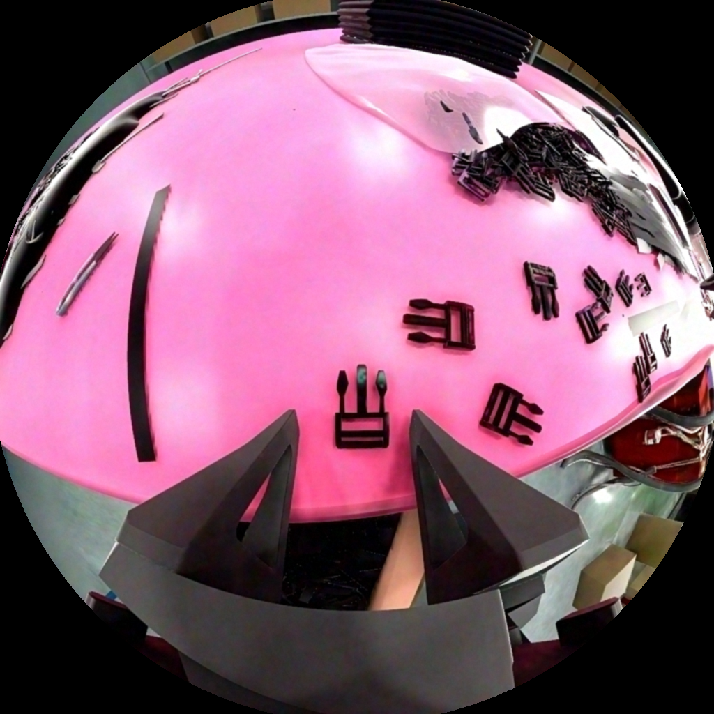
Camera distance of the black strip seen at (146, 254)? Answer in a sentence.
The z-distance from the camera to the black strip seen at (146, 254) is 123 mm.

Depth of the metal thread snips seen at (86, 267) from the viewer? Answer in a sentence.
Seen from the camera, the metal thread snips seen at (86, 267) lie at a depth of 123 mm.

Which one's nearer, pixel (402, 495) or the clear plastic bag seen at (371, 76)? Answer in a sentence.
Between pixel (402, 495) and the clear plastic bag seen at (371, 76), the lens is nearest to pixel (402, 495).

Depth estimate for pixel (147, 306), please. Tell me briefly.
Pixel (147, 306) has a depth from the camera of 118 mm.

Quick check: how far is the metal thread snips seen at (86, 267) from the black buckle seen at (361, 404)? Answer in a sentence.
The metal thread snips seen at (86, 267) and the black buckle seen at (361, 404) are 268 mm apart.

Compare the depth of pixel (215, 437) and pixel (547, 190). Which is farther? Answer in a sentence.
Ranking pixel (215, 437) and pixel (547, 190) by depth, the farther comes out as pixel (547, 190).

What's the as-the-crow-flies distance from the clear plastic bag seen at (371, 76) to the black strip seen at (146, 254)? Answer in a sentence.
The estimated distance from the black strip seen at (146, 254) to the clear plastic bag seen at (371, 76) is 274 mm.

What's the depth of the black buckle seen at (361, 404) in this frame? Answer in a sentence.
The distance from the camera to the black buckle seen at (361, 404) is 103 mm.

